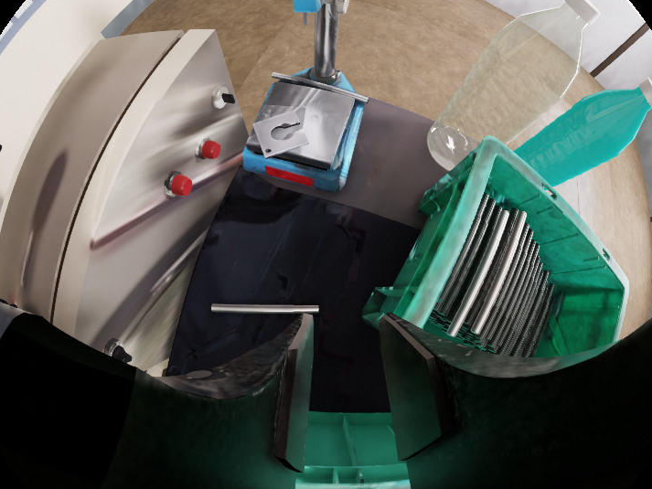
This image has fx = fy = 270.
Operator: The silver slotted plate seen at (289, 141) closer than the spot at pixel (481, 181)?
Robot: Nope
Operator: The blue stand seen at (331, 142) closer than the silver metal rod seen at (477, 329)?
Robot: Nope
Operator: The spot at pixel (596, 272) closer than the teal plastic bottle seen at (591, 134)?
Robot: Nope
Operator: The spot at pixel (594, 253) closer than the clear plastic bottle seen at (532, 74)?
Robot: Nope
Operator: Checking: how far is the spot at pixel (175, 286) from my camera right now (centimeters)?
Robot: Approximately 28 cm
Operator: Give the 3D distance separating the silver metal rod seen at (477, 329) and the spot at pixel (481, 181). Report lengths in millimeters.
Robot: Approximately 129 mm
